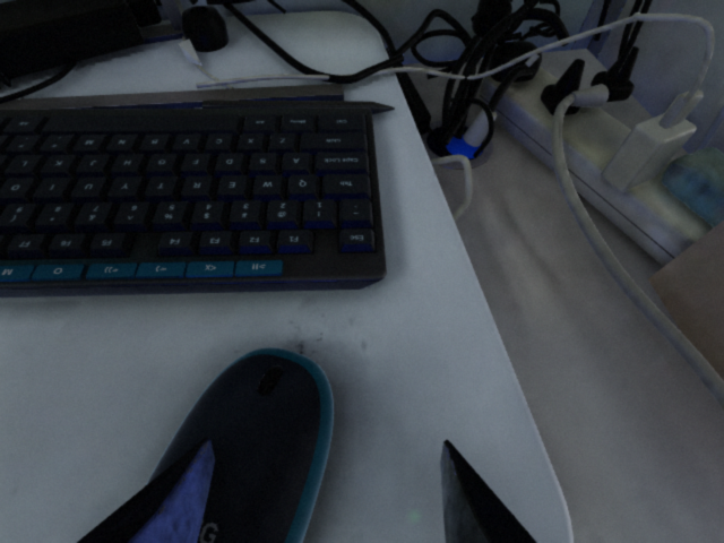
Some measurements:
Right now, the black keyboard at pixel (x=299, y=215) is 12.7 cm from the gripper tips.
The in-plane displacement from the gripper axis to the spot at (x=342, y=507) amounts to 0.2 cm to the right and 5.1 cm down.
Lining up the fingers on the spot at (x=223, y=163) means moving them 7.1 cm to the left and 6.7 cm up.
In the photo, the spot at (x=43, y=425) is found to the left of the gripper.
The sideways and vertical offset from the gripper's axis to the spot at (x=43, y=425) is 12.3 cm to the left and 3.2 cm down.
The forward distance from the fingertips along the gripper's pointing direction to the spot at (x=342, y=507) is 2.7 cm.
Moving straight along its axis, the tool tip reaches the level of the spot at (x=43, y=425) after 4.7 cm.
